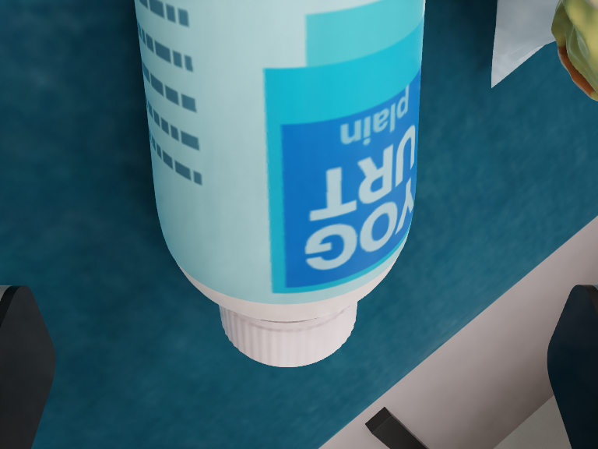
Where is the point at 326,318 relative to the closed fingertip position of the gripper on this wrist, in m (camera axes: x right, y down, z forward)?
(0.007, 0.014, 0.070)

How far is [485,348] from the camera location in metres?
1.841

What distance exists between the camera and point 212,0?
11.2 centimetres

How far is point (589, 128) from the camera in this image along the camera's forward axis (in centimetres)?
28.1

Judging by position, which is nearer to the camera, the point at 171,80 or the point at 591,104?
the point at 171,80

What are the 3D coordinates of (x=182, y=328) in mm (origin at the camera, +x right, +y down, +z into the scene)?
(-40, 36, 229)

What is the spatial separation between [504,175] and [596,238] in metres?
1.711

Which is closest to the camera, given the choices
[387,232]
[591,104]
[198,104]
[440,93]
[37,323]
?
[37,323]

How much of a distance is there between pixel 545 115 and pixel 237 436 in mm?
181

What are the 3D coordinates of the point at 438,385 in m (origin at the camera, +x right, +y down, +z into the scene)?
(0.385, 0.443, 1.827)

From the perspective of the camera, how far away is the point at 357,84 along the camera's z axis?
0.404ft

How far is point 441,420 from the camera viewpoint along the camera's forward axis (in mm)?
1945

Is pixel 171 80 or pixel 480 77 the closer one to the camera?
pixel 171 80

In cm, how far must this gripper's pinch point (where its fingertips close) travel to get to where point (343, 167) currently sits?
3.4

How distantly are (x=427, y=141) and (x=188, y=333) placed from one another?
108mm

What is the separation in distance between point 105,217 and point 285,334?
62 mm

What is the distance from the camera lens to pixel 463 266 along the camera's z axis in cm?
29.1

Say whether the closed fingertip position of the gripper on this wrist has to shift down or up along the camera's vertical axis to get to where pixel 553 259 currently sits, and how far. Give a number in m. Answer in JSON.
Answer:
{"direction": "down", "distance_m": 0.080}

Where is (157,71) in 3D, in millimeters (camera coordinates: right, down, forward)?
(-28, -30, 130)

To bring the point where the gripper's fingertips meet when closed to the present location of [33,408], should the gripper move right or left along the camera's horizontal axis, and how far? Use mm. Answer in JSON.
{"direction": "left", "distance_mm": 41}

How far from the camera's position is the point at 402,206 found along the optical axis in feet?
0.503

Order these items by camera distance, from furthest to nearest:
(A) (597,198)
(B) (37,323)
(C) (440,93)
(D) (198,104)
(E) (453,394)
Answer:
1. (E) (453,394)
2. (A) (597,198)
3. (C) (440,93)
4. (D) (198,104)
5. (B) (37,323)

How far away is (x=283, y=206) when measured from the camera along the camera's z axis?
13.5 centimetres

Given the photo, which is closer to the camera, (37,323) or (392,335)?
(37,323)

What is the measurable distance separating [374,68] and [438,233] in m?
0.156

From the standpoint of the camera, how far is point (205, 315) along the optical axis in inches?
9.08

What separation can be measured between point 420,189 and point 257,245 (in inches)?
4.80
